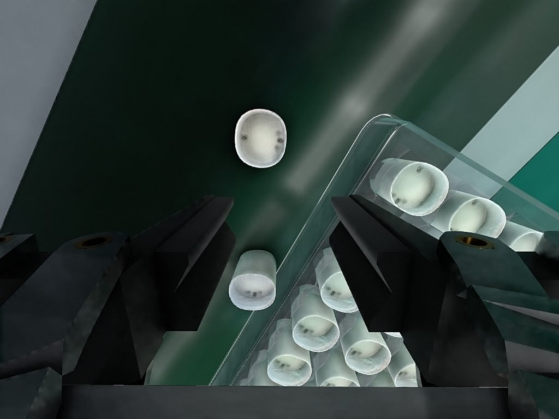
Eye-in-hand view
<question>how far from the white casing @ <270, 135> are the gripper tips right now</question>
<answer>I estimate 5.7cm.</answer>
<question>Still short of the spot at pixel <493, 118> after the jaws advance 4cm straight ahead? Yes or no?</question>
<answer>Yes</answer>
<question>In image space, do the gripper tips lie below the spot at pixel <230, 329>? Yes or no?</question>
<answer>No.</answer>
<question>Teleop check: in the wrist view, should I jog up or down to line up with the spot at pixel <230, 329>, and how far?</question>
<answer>Move 12.1cm down.</answer>
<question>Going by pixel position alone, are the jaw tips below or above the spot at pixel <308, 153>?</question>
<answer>The jaw tips appear below the spot at pixel <308, 153> in the photo.</answer>
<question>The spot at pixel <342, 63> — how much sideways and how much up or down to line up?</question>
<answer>That's 3.6cm right and 7.9cm up.</answer>
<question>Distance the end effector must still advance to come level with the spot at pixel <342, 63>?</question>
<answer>Close to 6.5cm.</answer>
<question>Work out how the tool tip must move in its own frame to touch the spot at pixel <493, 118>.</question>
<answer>It's 13.6cm right, 4.8cm up and 6.6cm forward.</answer>
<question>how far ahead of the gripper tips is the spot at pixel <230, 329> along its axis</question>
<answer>The spot at pixel <230, 329> is 6.7cm ahead.</answer>
